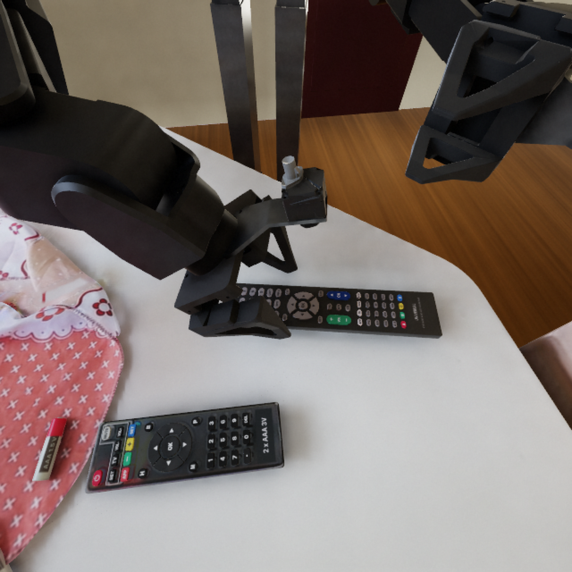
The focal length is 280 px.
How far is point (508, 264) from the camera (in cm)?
132.6
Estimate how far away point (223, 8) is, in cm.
41.0
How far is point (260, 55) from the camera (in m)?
1.684
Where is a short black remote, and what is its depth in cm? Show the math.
Location: (238, 433)
Opposite edges: (92, 458), (281, 433)
Span in pixels = √((281 - 92)² + (458 - 433)²) = 191 px
Physical span ≈ 14.3 cm
Distance from the camera = focal length × physical span / span in pixels = 280 × 14.3 / 191 = 21.0 cm
